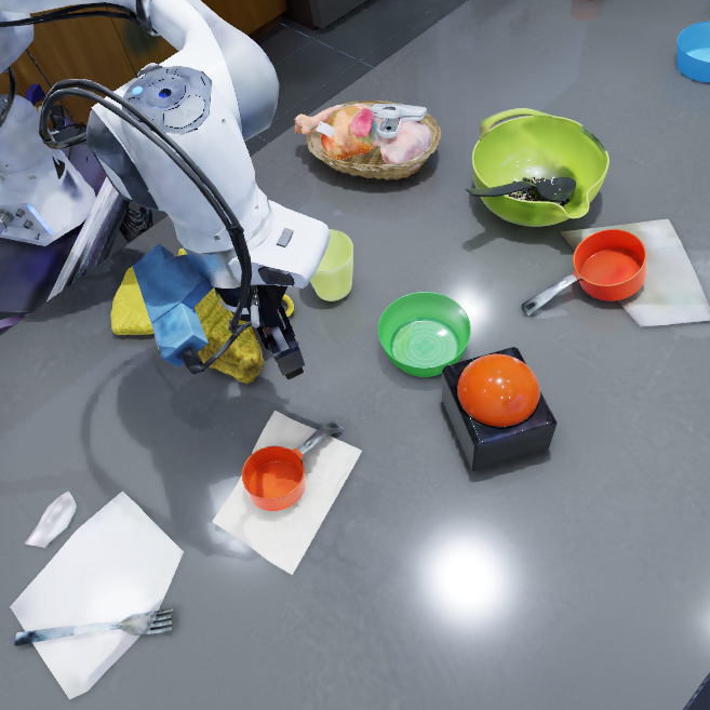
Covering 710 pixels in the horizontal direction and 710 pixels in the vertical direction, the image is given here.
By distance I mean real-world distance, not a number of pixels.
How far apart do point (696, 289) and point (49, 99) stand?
812 millimetres

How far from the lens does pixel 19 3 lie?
0.567m

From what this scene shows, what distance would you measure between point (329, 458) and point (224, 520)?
147 mm

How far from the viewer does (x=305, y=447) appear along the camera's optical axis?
2.616 ft

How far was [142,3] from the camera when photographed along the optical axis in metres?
0.566

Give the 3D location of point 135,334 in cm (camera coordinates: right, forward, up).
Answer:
(-32.9, 94.6, 3.1)

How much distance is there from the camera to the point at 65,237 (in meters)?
1.186

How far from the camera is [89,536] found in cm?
79.4

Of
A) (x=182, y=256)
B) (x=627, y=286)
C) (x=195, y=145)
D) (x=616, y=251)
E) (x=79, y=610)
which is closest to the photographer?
(x=195, y=145)

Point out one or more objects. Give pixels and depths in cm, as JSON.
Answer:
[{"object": "white paper sheet", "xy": [115, 576], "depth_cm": 76.4}, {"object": "red measuring cup", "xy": [604, 254], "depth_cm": 91.7}, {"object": "green bowl", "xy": [413, 329], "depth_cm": 90.3}, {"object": "dark utensil", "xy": [545, 188], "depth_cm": 99.4}]

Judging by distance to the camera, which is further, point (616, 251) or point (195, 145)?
point (616, 251)

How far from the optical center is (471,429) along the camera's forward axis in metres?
0.734

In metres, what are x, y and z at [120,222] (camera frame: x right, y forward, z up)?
(-0.469, 1.250, 0.265)

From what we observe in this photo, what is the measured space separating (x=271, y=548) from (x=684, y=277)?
650mm

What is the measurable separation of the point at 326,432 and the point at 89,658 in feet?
1.206

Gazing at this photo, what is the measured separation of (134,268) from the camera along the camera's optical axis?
24.67 inches

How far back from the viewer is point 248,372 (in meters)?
0.874

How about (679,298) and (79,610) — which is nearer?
(79,610)
